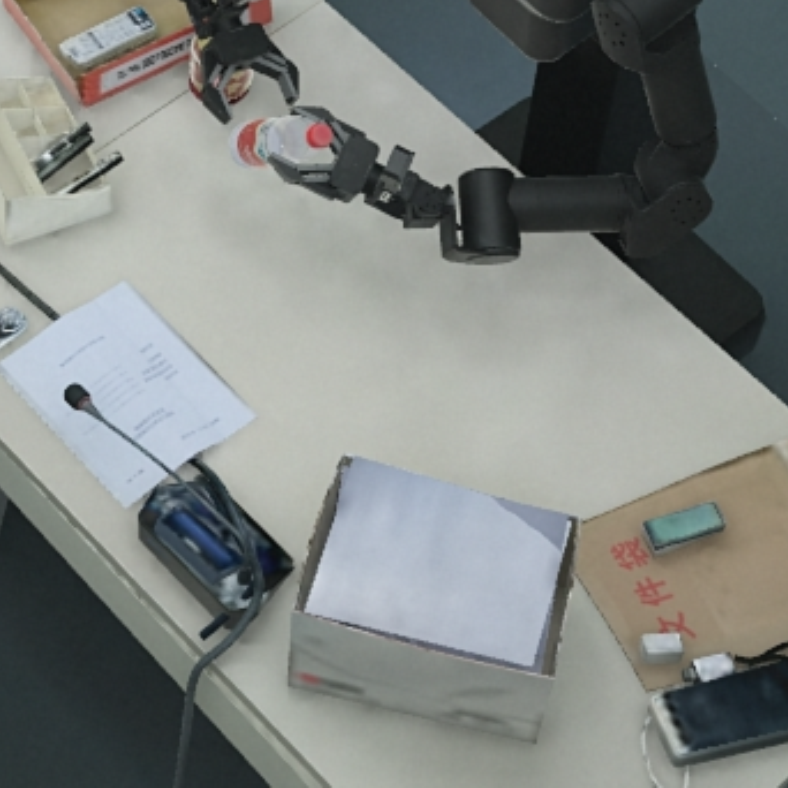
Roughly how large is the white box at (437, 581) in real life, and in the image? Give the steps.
Actual span: about 30.1 cm
Edge pixels: (407, 714), (459, 486)
Span in pixels = sqrt((459 - 407)^2 + (714 - 486)^2) = 234 px
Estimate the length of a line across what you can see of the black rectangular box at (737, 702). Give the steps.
Actual span: about 9.9 cm
Edge pixels: (730, 675), (750, 750)
Span in pixels = sqrt((750 - 730)^2 + (750 - 675)^2) = 78 px
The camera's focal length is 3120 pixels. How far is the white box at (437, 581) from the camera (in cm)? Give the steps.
Distance from the camera = focal length * actual span / span in pixels = 3120 * 30.1 / 234 = 401.3 cm
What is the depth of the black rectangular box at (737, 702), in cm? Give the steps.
Distance from the camera = focal length * actual span / span in pixels = 3120 * 9.9 / 78 = 396.0 cm
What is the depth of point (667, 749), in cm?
393.3
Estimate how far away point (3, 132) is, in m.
4.401
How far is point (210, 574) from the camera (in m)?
3.979
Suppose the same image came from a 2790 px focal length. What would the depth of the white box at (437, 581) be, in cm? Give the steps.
Distance from the camera = focal length * actual span / span in pixels = 2790 * 30.1 / 234 = 358.9 cm
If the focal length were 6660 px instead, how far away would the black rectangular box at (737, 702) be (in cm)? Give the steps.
Distance from the camera = focal length * actual span / span in pixels = 6660 * 9.9 / 78 = 845.3 cm
